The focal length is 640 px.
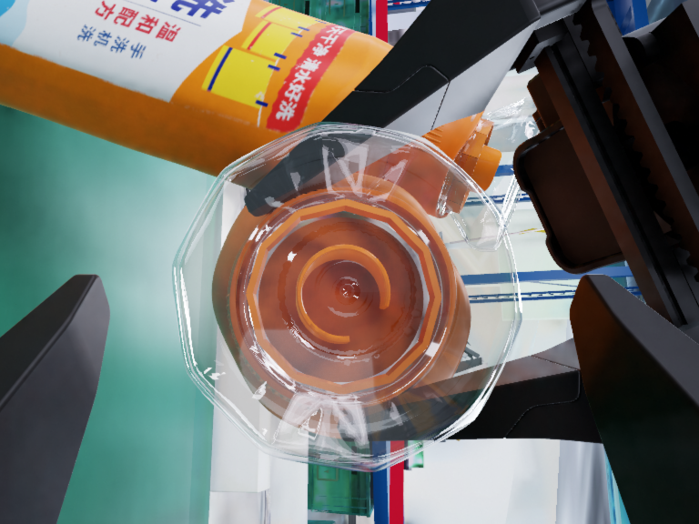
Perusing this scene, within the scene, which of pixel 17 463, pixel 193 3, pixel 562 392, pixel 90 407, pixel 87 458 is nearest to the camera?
pixel 17 463

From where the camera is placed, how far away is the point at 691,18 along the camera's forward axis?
0.410ft

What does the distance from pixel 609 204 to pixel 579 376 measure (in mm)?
46

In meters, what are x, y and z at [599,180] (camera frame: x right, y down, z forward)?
(0.058, -0.019, 0.151)

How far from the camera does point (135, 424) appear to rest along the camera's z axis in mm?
505

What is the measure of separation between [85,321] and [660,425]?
0.089 metres

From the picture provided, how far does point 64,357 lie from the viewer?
96mm

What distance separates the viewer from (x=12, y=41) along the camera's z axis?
0.265m

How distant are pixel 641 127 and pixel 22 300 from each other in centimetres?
35.0

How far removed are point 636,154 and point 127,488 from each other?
18.19 inches

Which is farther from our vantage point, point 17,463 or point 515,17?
point 515,17

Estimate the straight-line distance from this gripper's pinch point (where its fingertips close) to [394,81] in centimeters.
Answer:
4.9

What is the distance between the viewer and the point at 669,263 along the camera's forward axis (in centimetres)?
14.6

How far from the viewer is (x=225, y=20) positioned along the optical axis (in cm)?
26.3

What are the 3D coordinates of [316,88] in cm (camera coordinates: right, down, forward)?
(-1.3, -6.7, 24.5)

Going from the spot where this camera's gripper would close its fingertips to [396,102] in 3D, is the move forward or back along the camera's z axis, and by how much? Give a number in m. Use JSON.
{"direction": "forward", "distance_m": 0.018}

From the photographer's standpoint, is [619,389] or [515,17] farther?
[515,17]

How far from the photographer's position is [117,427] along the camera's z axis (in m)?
0.477

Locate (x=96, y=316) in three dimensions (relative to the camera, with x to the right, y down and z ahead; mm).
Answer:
(-44, 9, 109)

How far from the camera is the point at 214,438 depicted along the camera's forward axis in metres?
0.691

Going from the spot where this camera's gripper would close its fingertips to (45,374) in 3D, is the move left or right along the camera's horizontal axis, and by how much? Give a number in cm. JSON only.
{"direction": "left", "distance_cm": 4.3}

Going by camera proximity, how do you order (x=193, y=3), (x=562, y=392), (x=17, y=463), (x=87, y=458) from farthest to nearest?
1. (x=87, y=458)
2. (x=193, y=3)
3. (x=562, y=392)
4. (x=17, y=463)

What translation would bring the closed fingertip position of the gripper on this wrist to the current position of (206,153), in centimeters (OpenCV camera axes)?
(-5.9, -5.2, 14.9)

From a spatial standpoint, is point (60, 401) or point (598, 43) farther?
point (598, 43)

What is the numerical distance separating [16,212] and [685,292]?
1.161 feet

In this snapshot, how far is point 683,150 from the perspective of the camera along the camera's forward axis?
146 mm

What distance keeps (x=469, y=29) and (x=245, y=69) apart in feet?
0.468
